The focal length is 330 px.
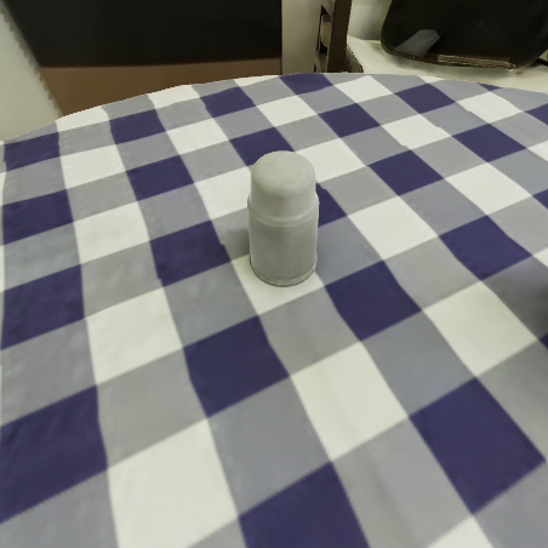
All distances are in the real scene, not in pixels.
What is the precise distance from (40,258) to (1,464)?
0.12m

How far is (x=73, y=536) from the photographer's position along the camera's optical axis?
134 mm

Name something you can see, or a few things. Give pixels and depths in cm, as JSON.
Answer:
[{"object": "stepped cylinder", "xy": [285, 211], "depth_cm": 15.1}]

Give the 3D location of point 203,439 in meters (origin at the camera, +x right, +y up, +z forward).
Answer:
(-0.032, -0.075, 0.152)

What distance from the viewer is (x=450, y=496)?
5.39 inches

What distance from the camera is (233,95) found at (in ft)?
1.06

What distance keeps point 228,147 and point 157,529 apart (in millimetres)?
252

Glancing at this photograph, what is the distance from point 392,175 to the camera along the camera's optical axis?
251 millimetres

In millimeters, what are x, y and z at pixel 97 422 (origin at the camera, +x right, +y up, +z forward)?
(-82, -69, 157)

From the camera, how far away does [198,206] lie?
0.775 ft

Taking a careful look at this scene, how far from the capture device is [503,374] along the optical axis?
0.539ft

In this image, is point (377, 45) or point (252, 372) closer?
point (252, 372)

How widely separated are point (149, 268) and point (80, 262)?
45 mm

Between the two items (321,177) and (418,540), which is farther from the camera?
(321,177)

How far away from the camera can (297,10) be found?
1.02 m

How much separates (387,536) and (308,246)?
5.04 inches

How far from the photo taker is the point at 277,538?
0.430 ft

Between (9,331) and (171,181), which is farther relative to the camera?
(171,181)
